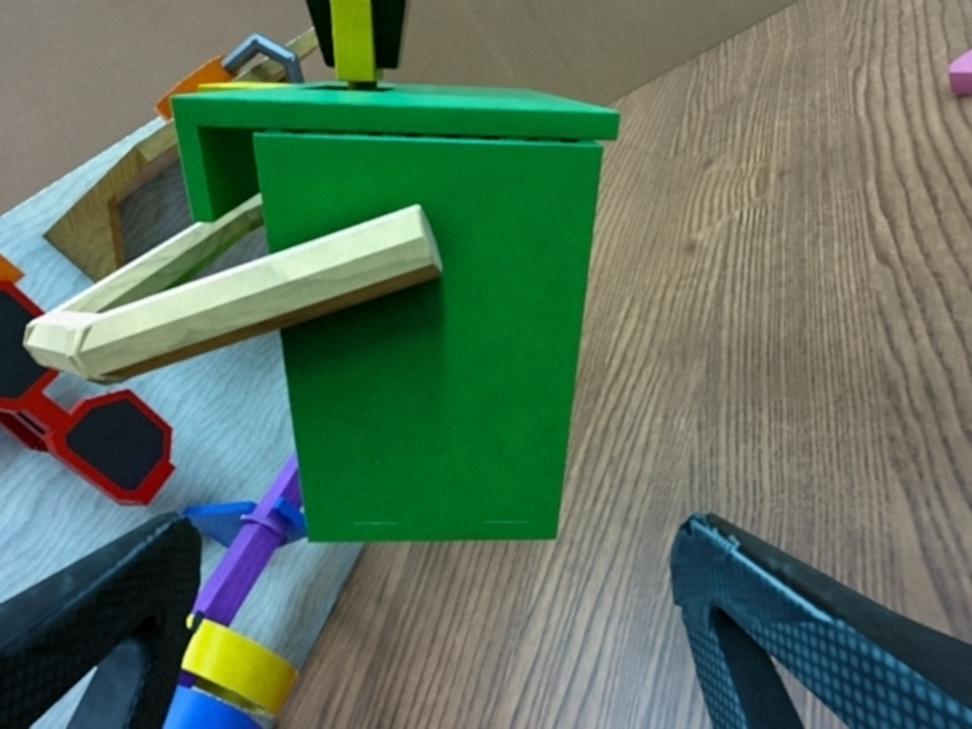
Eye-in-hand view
Prompt: pointing line of jaws within 4.2 centimetres of the green box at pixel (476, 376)
Response: Yep

Prompt: how much to nudge the hand left or right for the yellow bangle
Report lengths in cm. A rough figure will do. Don't use digits.
Response: Nine centimetres to the left

Prompt: Which would be closer to the fingertips, the spot at pixel (732, 349) or the spot at pixel (361, 146)?
Response: The spot at pixel (361, 146)

Prompt: Q: in the end effector's frame, how should the end effector translate to align with the spot at pixel (32, 539)? Report lengths in cm. A rough figure will do. Don't use digits.
Response: Nineteen centimetres to the left / thirteen centimetres down

Prompt: With 2.2 centimetres more along my pointing direction, would I still be short of the green box?
Response: Nope

Prompt: Please estimate how far the yellow bangle lies ahead of the gripper tips along its pointing axis. Report lengths in cm. A rough figure will do. Don't use digits.
Response: Eight centimetres

